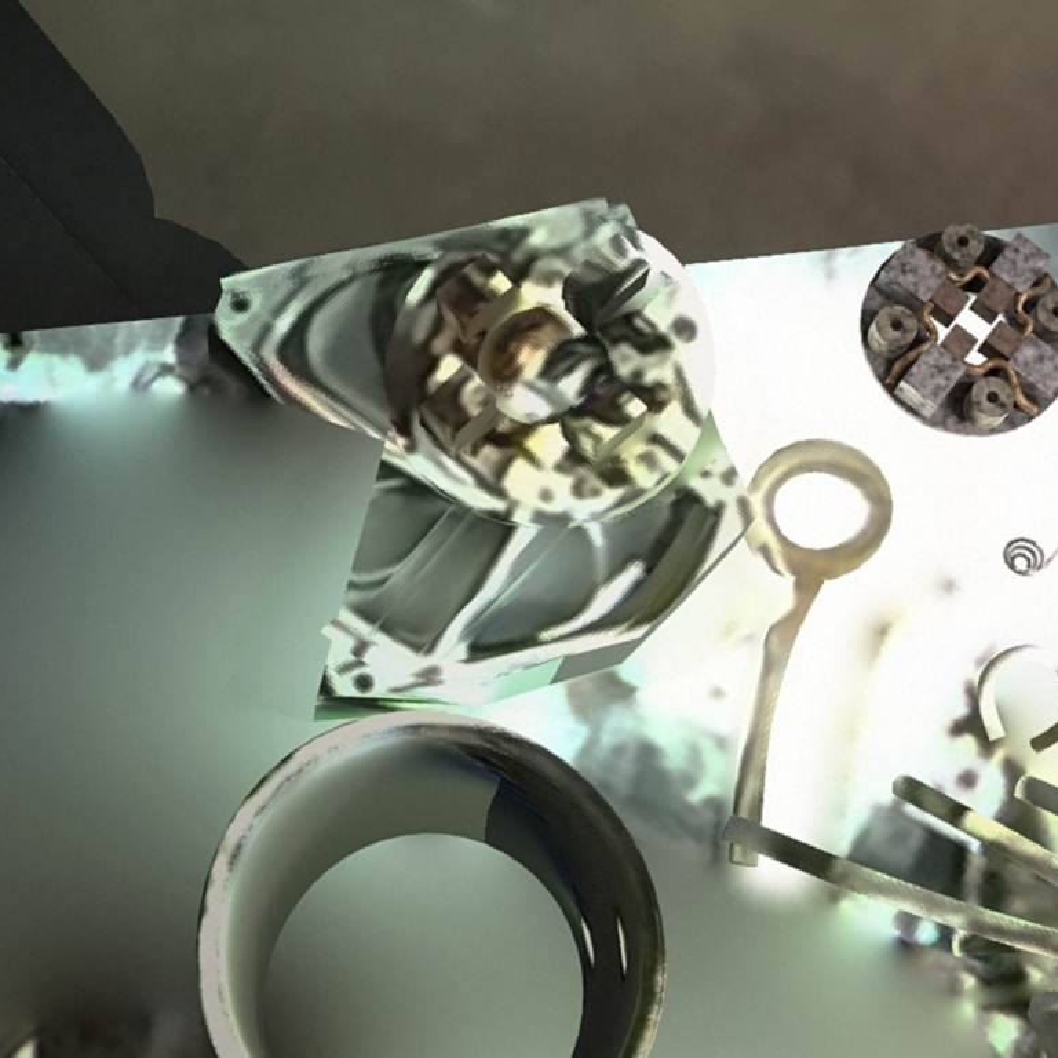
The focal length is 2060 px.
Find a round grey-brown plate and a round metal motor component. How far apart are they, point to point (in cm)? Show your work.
Round grey-brown plate: at (1020, 357), depth: about 56.9 cm
Round metal motor component: at (620, 356), depth: about 53.2 cm
Gap across the image: about 11.0 cm
Depth gap = 56.9 - 53.2 = 3.7 cm
Total distance = sqrt(gap across the image^2 + depth gap^2) = sqrt(11.0^2 + 3.7^2) = 11.6 cm
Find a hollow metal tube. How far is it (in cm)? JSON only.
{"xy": [234, 944], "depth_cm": 41.1}
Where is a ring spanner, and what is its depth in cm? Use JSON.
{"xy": [864, 486], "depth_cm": 55.9}
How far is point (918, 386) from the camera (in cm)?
56.3
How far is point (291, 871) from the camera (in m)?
0.477
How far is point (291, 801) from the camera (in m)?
0.404
